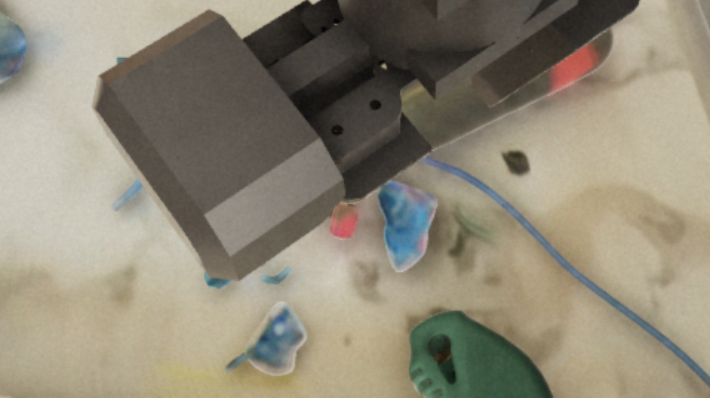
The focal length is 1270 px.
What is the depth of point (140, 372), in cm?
48.5
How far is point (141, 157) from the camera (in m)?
0.312
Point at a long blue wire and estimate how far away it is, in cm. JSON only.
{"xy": [641, 324], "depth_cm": 49.2}
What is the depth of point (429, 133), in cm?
51.3
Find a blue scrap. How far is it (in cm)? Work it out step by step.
Pixel: (400, 241)
Endpoints: (384, 228), (432, 219)
Apparent span = sqrt((432 - 384)**2 + (228 - 219)**2) = 49 px
True span ~ 2.0 cm
Depth = focal length * true span / apparent span = 1270 * 2.0 / 49 = 51.8 cm
